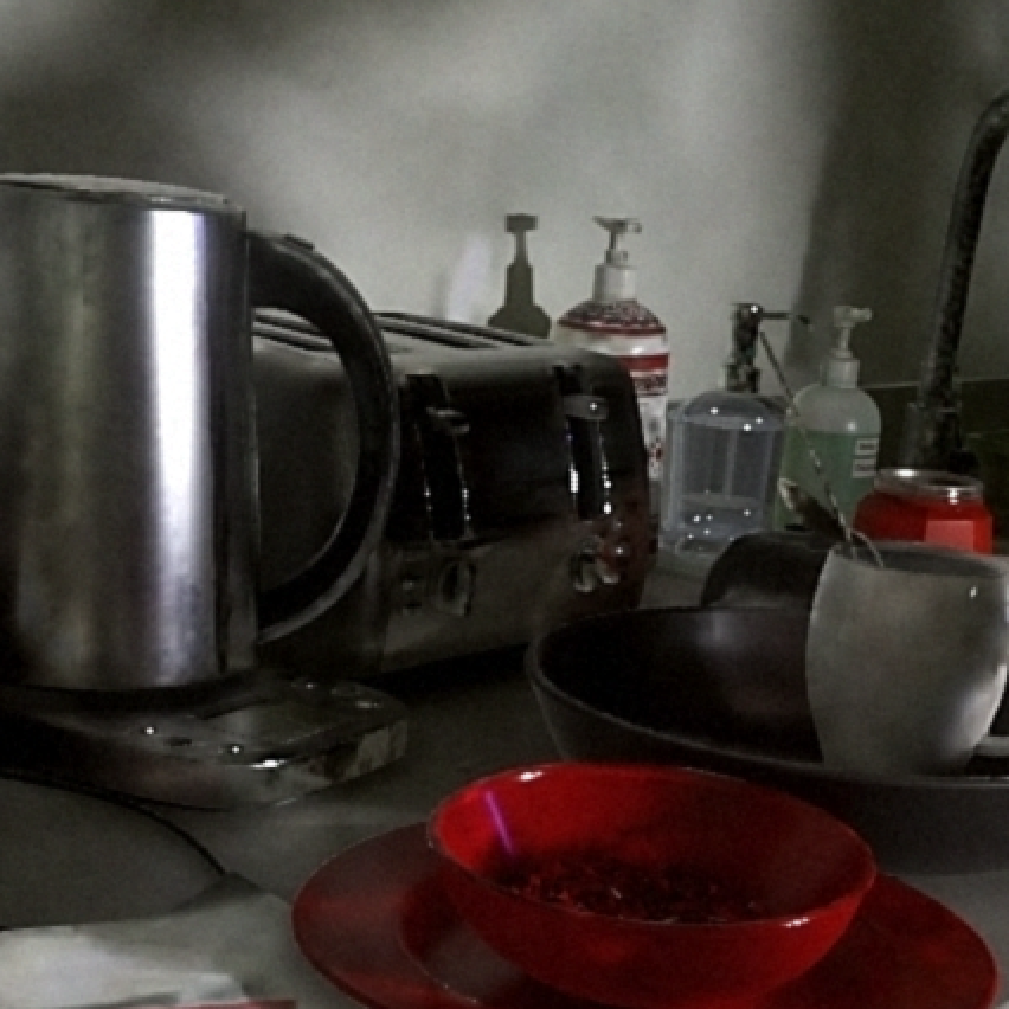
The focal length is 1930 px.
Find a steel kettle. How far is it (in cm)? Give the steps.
Location: (69, 524)
Endpoints: (156, 182), (175, 691)
Size in the image = √((175 - 156)² + (691 - 182)²) = 509 px
Actual size ≈ 23.3 cm
Distance from the camera = focal length × actual size / size in the image = 1930 × 23.3 / 509 = 88.3 cm
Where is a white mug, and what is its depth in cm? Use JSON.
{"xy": [929, 633], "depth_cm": 91.4}
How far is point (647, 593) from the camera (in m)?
1.377
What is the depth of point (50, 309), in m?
0.863
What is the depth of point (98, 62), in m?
1.097
